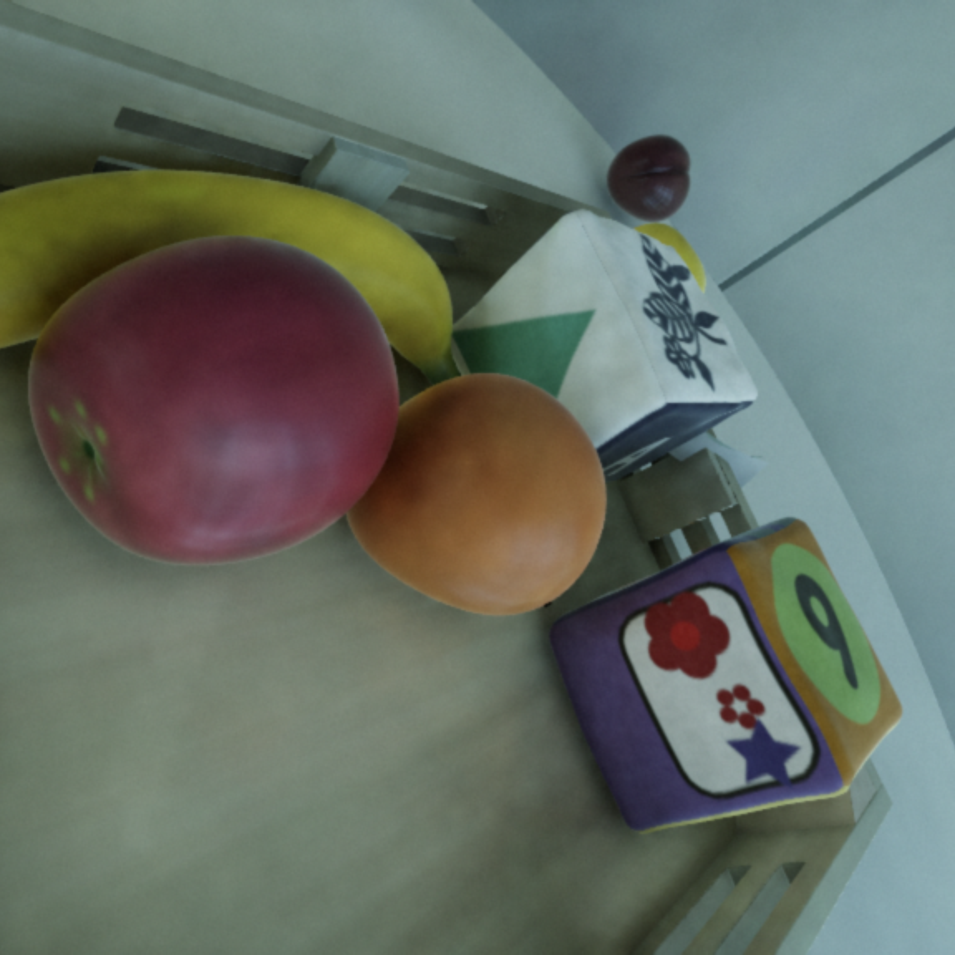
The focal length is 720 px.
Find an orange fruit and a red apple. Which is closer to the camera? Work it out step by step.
Orange fruit: pixel (509, 484), depth: about 18.1 cm
Red apple: pixel (179, 400), depth: about 13.2 cm
Comparison: 13.2 < 18.1
Closer: red apple
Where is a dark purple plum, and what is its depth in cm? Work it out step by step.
Position in the image: (657, 178)
Endpoints: (607, 178), (690, 178)
Apparent size = 690 - 607 = 83 px
Actual size: about 5.5 cm
Depth = focal length * actual size / apparent size = 720 * 5.5 / 83 = 47.7 cm
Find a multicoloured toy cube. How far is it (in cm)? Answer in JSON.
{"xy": [783, 655], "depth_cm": 21.1}
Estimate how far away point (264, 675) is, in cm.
18.5
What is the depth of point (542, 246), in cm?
25.2
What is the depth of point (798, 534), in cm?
25.8
